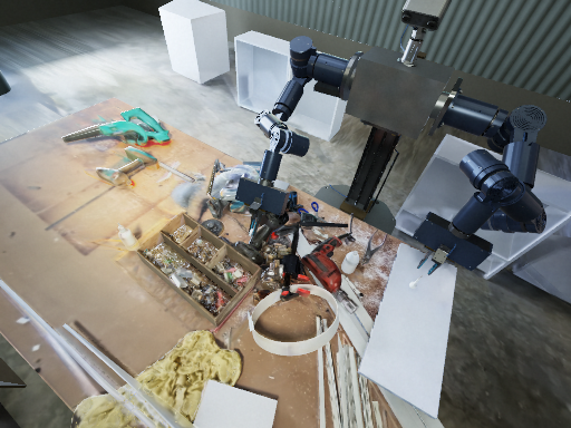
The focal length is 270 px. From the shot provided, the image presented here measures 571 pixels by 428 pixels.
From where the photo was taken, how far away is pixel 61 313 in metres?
0.81

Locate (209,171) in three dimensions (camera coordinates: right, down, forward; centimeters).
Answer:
(-36.8, -20.7, 128.2)

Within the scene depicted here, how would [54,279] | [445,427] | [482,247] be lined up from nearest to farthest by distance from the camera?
[482,247]
[54,279]
[445,427]

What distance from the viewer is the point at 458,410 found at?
55.08 inches

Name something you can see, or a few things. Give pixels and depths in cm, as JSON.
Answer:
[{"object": "red electric drill", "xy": [326, 268], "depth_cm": 90.8}, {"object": "parts tray", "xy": [181, 250], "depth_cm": 92.0}, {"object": "yellow cloth rag", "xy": [180, 370], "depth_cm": 72.2}, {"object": "white edge band coil", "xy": [332, 329], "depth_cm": 72.1}, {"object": "white board", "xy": [417, 351], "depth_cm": 74.1}]

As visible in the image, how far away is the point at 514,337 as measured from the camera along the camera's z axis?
167.5 centimetres

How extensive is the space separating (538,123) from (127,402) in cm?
136.5

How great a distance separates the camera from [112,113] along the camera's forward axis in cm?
153.7

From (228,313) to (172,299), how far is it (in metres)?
0.20

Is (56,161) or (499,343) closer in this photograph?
(56,161)

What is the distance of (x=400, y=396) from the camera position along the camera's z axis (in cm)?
66.8

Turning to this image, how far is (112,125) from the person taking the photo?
4.282ft

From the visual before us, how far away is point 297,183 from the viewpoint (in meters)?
2.43

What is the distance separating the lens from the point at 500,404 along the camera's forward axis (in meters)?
1.43

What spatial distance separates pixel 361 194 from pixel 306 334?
1.02 m

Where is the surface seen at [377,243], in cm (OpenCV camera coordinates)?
(37.3, 12.0, 107.9)

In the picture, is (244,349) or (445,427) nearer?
(244,349)

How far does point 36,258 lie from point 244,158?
1867 millimetres
